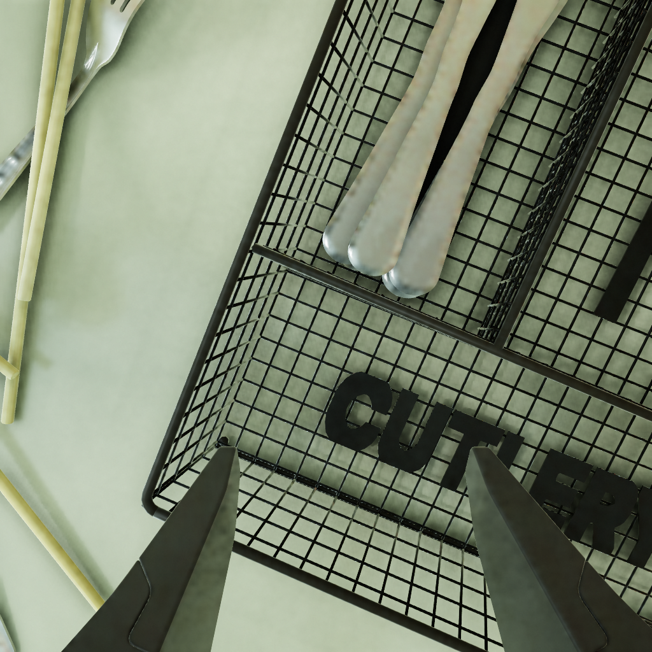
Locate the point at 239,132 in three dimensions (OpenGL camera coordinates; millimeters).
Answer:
(-35, 78, -218)

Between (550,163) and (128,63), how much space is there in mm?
172

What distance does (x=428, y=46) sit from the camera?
0.201 meters

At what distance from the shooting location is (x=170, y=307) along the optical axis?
0.227m

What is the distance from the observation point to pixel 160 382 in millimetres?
230

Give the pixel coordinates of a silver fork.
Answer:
(104, 15)

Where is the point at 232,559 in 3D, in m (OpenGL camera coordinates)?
(-0.041, -0.101, -0.236)

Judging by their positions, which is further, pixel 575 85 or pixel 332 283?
pixel 575 85

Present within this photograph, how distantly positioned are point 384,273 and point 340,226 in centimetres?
2.4

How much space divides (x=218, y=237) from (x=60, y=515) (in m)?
0.141

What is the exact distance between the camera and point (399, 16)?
0.676 ft

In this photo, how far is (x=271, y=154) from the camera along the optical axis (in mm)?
218

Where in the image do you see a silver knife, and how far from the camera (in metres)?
(389,221), 0.204 metres

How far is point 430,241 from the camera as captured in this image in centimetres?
20.6

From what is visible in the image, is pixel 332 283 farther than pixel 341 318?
No

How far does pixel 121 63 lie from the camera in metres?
0.219

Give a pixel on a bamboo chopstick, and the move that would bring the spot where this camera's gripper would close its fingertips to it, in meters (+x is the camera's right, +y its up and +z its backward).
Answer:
(49,49), offset (-0.113, 0.139, -0.076)

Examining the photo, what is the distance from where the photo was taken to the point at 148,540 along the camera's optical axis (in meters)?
0.238

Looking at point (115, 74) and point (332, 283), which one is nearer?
point (332, 283)

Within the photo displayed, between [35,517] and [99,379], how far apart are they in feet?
0.213
